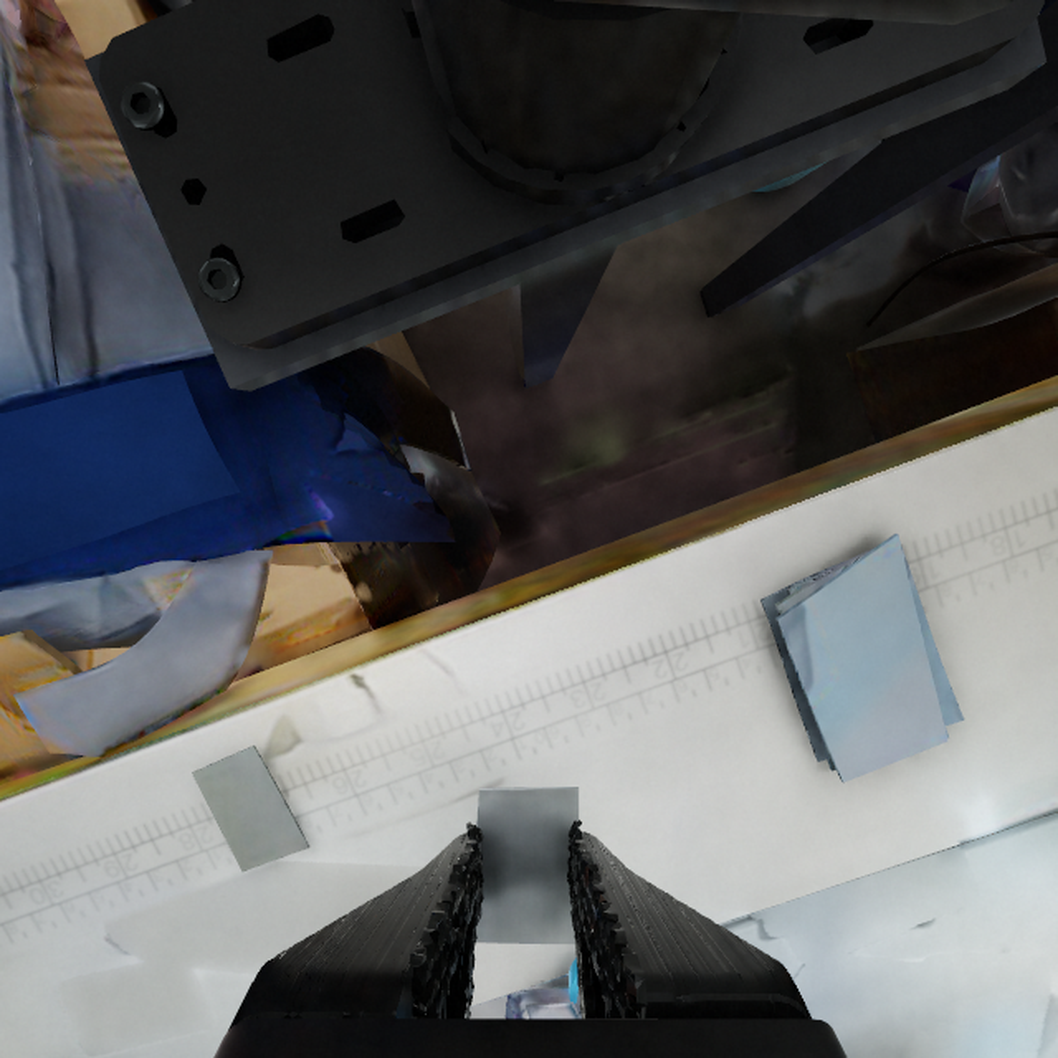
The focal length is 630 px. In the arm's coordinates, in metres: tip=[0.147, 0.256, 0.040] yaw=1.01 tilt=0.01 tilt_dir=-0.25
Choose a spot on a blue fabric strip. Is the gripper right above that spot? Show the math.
Blue fabric strip: at (91, 473)
Where the gripper would land: (526, 765)
Offset right in the image: about -0.140 m
Offset up in the image: about 0.087 m
Image right, in the arm's axes = (cos(yaw), sin(yaw)) = (cos(1.01), sin(1.01)) = (0.532, 0.847)
Image up, in the arm's axes = (-sin(yaw), cos(yaw)) = (-0.847, 0.532)
Move = offset right * image right + offset up * image up = -0.140 * (0.532, 0.847) + 0.087 * (-0.847, 0.532) = (-0.148, -0.072) m
Target = tip + move = (0.147, 0.256) + (-0.148, -0.072) = (-0.001, 0.184) m
Length of the move = sqrt((-0.148)^2 + (-0.072)^2) = 0.165 m
Lined up (within 0.02 m)? 0.165 >= 0.02, so no
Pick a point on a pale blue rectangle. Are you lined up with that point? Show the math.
Pale blue rectangle: at (881, 671)
Where the gripper would land: (526, 765)
Offset right in the image: about 0.100 m
Offset up in the image: about 0.032 m
Image right, in the arm's axes = (cos(yaw), sin(yaw)) = (cos(1.01), sin(1.01)) = (0.532, 0.847)
Image up, in the arm's axes = (-sin(yaw), cos(yaw)) = (-0.847, 0.532)
Move = offset right * image right + offset up * image up = 0.100 * (0.532, 0.847) + 0.032 * (-0.847, 0.532) = (0.026, 0.102) m
Target = tip + move = (0.147, 0.256) + (0.026, 0.102) = (0.173, 0.358) m
Length of the move = sqrt(0.026^2 + 0.102^2) = 0.105 m
Lined up (within 0.02 m)? 0.105 >= 0.02, so no
